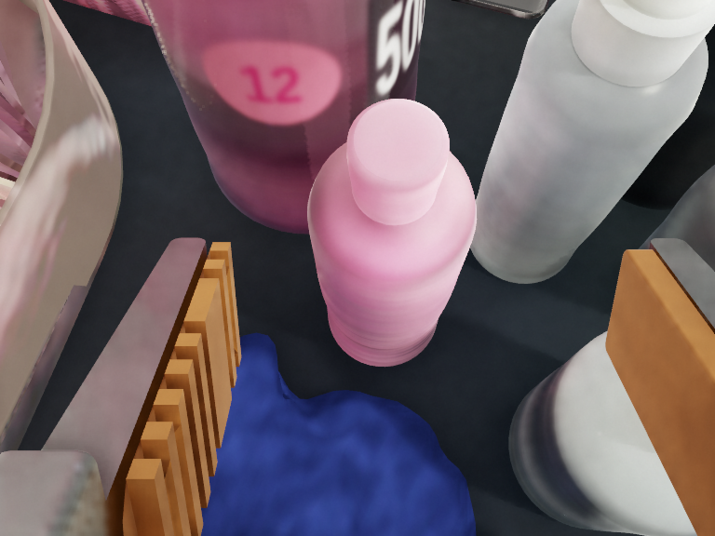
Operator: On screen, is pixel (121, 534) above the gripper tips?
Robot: no
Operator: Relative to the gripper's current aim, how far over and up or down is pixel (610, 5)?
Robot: 3.4 centimeters right / 2.4 centimeters up
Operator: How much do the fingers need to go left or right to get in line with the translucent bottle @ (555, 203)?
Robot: 3.8 centimeters right
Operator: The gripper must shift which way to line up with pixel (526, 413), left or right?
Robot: right
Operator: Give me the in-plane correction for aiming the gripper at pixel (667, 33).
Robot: 4.2 centimeters right / 2.0 centimeters up
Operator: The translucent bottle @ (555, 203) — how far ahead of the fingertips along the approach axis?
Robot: roughly 8.2 centimeters
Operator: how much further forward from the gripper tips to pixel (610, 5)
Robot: roughly 5.2 centimeters
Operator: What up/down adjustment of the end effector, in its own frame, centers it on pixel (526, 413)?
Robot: 8.2 centimeters down
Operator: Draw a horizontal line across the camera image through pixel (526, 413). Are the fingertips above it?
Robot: yes
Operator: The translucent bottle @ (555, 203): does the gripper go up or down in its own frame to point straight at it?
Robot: down
